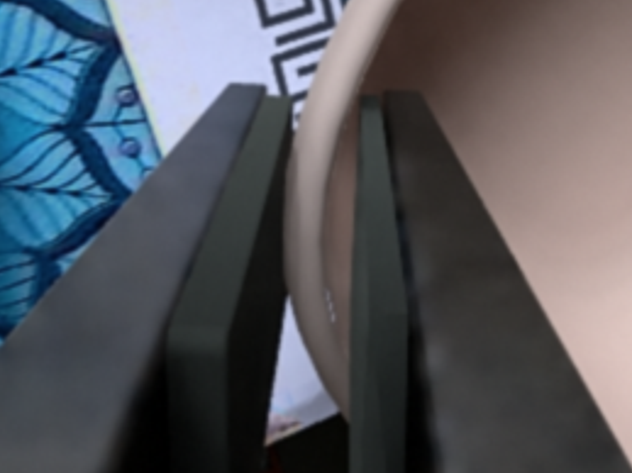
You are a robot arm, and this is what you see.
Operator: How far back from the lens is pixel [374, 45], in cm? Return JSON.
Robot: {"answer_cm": 5.8}
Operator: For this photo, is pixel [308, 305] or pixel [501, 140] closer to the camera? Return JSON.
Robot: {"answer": "pixel [308, 305]"}
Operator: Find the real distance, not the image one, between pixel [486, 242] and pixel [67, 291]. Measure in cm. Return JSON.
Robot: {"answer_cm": 2.4}
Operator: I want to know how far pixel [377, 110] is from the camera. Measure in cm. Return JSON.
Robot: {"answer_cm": 6.4}
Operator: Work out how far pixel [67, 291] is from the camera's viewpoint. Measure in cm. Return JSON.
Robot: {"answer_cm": 3.7}
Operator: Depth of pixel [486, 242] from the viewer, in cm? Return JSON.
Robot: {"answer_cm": 4.2}
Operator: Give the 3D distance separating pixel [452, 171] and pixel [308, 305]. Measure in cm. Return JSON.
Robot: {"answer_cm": 2.2}
